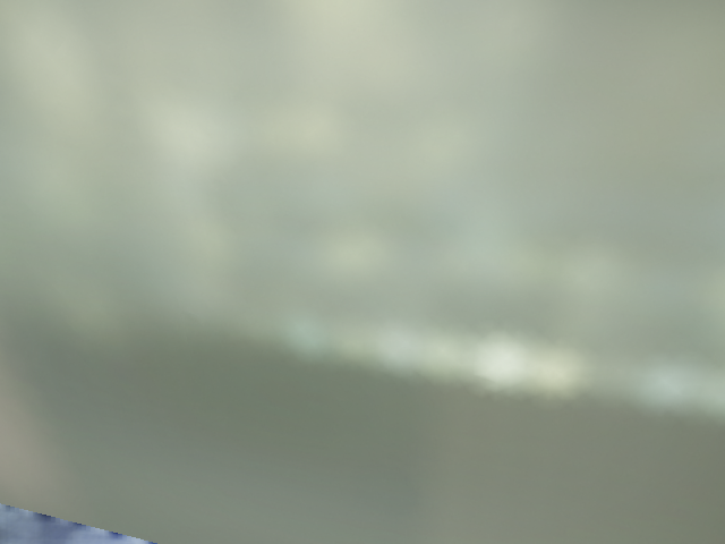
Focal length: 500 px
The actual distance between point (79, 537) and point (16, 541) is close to 0.19 m.
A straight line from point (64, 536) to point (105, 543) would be 0.14 m long.
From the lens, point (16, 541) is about 1.54 m away.
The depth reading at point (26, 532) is 1.57 m.
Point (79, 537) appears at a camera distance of 1.55 m.
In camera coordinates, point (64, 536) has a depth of 1.55 m.
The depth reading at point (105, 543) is 1.53 m.
